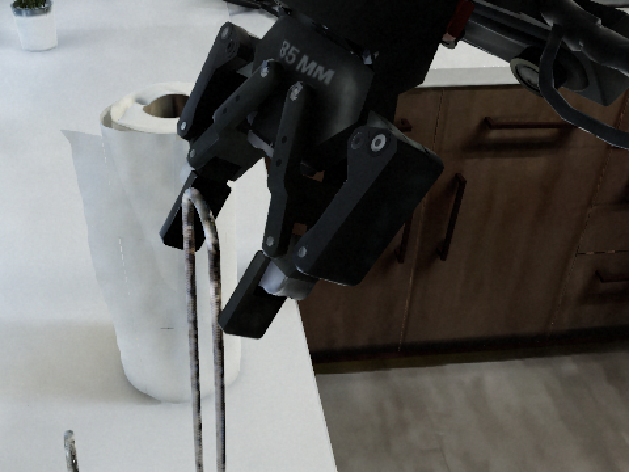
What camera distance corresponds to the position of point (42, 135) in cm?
106.1

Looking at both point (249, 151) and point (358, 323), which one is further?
point (358, 323)

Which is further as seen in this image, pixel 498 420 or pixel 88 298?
pixel 498 420

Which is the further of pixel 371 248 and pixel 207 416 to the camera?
pixel 207 416

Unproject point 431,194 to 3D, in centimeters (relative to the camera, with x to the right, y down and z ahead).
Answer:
(25.7, -9.1, 153.4)

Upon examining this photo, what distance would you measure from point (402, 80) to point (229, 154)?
3.61 inches

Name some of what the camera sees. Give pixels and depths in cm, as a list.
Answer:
- black wire paper towel holder (203, 213): 28.1 cm
- small potted grass plant (42, 12): 130.1 cm

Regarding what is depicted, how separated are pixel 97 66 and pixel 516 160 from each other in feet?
2.934

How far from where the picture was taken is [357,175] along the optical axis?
23.5 cm

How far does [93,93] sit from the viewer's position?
119.5cm

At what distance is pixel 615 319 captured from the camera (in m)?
1.870

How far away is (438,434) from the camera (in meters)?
1.720

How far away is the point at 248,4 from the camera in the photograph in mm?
1597

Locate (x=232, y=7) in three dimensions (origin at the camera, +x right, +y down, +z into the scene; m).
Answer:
(-0.193, -0.538, 1.617)

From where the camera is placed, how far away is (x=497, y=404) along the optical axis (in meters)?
1.811

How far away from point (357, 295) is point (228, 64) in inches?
54.29

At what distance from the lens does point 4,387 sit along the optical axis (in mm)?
646

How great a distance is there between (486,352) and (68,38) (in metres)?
1.355
